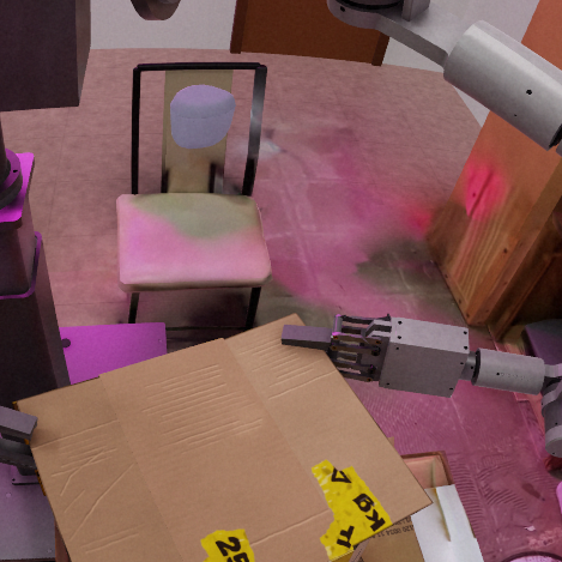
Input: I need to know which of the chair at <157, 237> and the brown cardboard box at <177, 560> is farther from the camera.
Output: chair
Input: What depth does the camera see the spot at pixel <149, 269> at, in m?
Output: 1.662
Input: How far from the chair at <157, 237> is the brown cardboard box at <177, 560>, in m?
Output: 1.310
